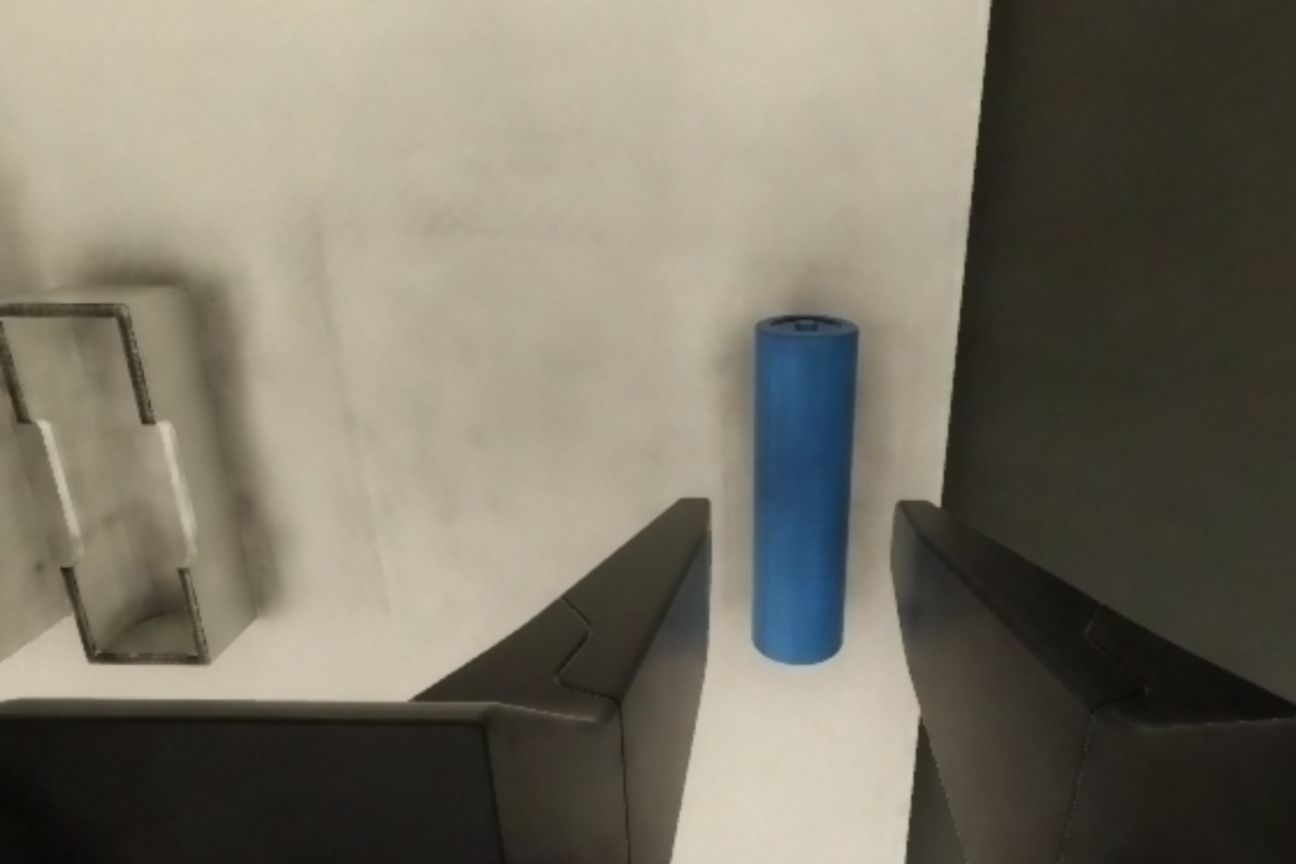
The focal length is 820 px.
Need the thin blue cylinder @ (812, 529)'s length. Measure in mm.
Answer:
50
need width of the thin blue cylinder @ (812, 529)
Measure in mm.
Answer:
14
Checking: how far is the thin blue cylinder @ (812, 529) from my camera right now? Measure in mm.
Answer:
113
